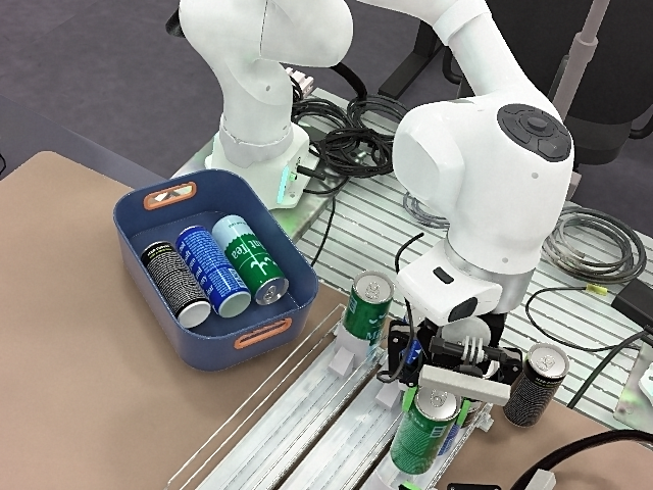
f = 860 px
Prompt: How do pixel (225,49) and pixel (634,435) compare, which is closer to the camera? Reply in plain English.
Response: Between pixel (225,49) and pixel (634,435), the one more in the foreground is pixel (634,435).

Prompt: depth from camera for the white beverage can dispenser at (318,383)
Reply in plain English.
Response: From the viewpoint of this photo, the white beverage can dispenser at (318,383) is 1104 mm away.

Prompt: depth check: pixel (105,230) beyond the green beverage can at (364,292)? Answer yes or no.
Response: yes

Prompt: Pixel (81,305) or pixel (366,164), farther from camera? Reply in plain English.
Response: Of pixel (81,305) and pixel (366,164), the camera is farther from pixel (366,164).

Prompt: Which one is more distant from the lens: pixel (13,219) or pixel (505,88)? Reply in plain English.
Response: Depth comparison of pixel (13,219) and pixel (505,88): the farther is pixel (13,219).

